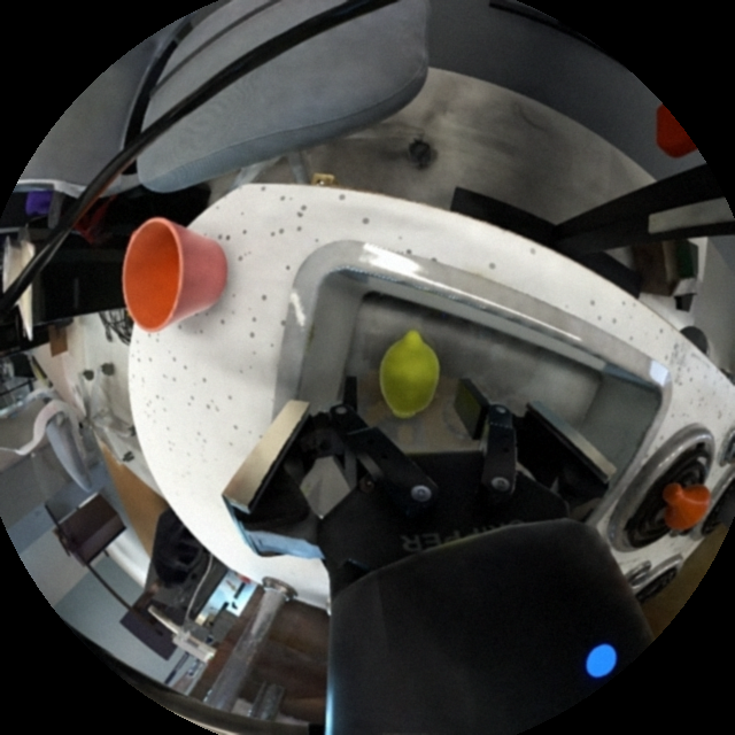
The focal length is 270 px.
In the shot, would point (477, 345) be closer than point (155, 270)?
No

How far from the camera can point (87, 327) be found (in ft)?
3.261

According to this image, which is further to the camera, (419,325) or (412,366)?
(419,325)

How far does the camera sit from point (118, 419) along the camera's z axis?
43.92 inches

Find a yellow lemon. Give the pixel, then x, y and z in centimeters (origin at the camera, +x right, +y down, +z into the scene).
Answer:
(402, 378), at (2.1, 0.6, 16.0)

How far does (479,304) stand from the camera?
114 mm

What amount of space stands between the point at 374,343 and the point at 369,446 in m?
0.116

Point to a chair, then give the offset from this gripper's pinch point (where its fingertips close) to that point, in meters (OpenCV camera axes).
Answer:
[70,436], offset (-1.290, 0.285, 0.465)

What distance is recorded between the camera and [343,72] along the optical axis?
167 mm

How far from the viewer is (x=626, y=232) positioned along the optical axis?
10.26 inches

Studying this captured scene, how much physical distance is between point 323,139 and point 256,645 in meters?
0.517

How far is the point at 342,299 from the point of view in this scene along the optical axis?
15.8 cm

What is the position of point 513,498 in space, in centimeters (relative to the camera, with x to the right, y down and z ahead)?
(4.7, 4.2, 7.2)

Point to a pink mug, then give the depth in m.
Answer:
(188, 280), 0.100 m

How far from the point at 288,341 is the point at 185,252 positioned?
0.069 metres

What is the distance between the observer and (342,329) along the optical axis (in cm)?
17.5

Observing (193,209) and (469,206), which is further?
(193,209)

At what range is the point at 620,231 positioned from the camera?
27.0 cm

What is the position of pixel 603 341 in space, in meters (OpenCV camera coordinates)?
(0.123, -0.013, 0.104)
